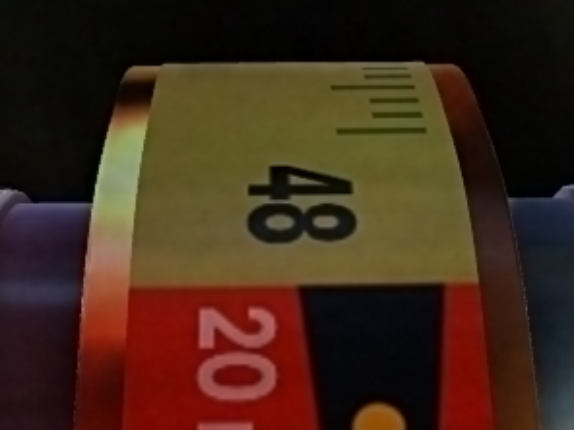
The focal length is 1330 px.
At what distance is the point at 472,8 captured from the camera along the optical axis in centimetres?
15.4

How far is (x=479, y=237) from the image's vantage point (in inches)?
3.63

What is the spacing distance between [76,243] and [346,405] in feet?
0.117

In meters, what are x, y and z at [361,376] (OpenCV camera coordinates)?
(0.005, 0.010, 0.086)

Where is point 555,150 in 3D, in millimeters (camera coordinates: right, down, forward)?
(31, -7, 151)

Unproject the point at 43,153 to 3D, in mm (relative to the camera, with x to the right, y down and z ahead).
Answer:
(-28, -7, 152)

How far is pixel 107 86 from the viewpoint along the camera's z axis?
0.498 ft

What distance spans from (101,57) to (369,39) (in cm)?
3.0

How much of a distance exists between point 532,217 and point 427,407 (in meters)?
0.034

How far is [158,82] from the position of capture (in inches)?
4.45

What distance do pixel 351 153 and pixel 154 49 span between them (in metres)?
0.059

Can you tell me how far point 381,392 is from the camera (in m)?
0.085

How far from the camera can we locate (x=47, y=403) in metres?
0.102

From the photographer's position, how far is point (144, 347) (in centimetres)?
8.7

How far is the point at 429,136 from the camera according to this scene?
10.2cm

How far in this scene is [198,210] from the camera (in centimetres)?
9.4
